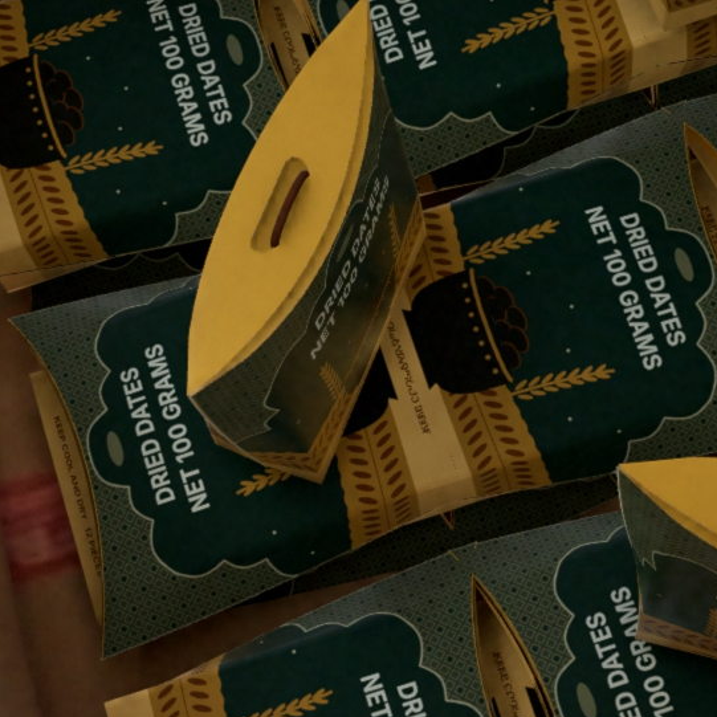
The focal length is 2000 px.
Question: With pixel (654, 573) as zero, what's the depth of pixel (399, 612)?
Answer: Roughly 3.9 inches.

Question: With pixel (655, 513) as zero, what's the depth of pixel (127, 608)?
Answer: Roughly 6.0 inches.

Question: By what amount is pixel (416, 199) deeper than pixel (208, 416)?
Answer: Roughly 4.0 inches.

Question: In the actual world, pixel (416, 199) is how far from pixel (208, 416)?
Answer: Roughly 5.7 inches.

Question: From this vantage point, how far off is pixel (627, 506)?
Answer: Roughly 24.4 inches.

Question: If you measured straight from pixel (399, 612) to pixel (627, 506) with a ruler, what would you get?
Answer: Roughly 5.6 inches.

